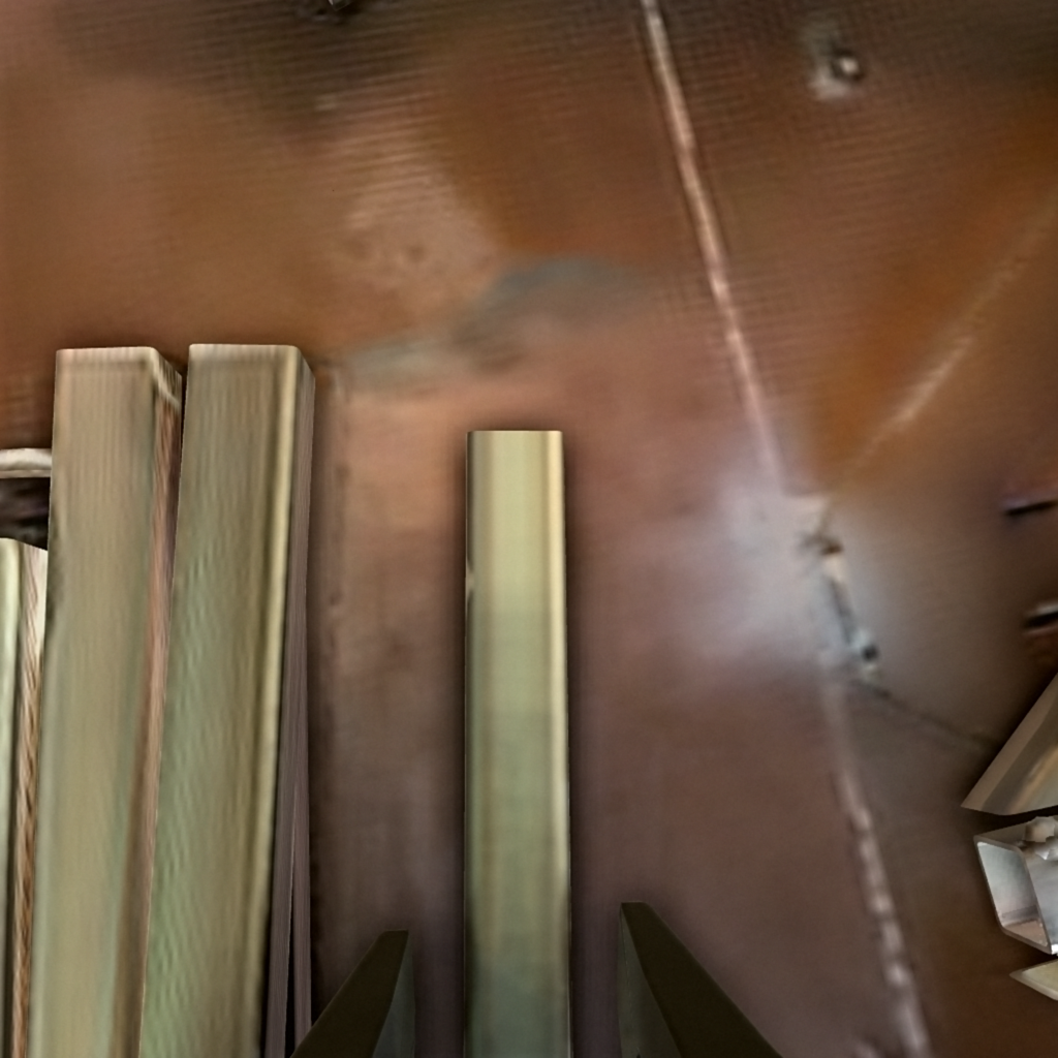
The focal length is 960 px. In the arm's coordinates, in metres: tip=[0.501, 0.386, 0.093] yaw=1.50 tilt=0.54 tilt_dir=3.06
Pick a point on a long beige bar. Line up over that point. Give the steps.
Long beige bar: pixel (507, 819)
Where the gripper would land: (514, 938)
Error right in the picture ≈ -0.001 m
Error up in the picture ≈ 0.015 m
Picture right, in the arm's axes = (cos(yaw), sin(yaw)) = (cos(1.50), sin(1.50)) = (0.071, 0.997)
Picture up, in the arm's axes = (-sin(yaw), cos(yaw)) = (-0.997, 0.071)
Move = error right × picture right + error up × picture up = -0.001 × (0.071, 0.997) + 0.015 × (-0.997, 0.071) = (-0.015, 0.000) m
Target = tip + move = (0.501, 0.386) + (-0.015, 0.000) = (0.486, 0.386) m
Distance to move = √((-0.015)² + 0.000²) = 0.015 m
Lined up to begin with (within 0.02 m)? 0.015 < 0.02, so yes
